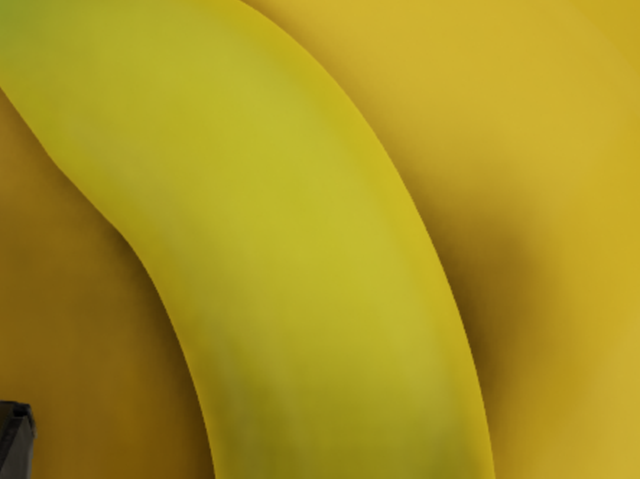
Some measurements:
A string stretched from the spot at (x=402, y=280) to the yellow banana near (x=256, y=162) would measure 2.2 cm.
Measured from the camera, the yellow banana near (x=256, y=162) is 12.0 cm away.
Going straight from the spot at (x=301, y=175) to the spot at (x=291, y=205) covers 0.4 cm.
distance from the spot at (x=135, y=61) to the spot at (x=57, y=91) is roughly 1.1 cm
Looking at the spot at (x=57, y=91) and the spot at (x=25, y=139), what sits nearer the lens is the spot at (x=57, y=91).
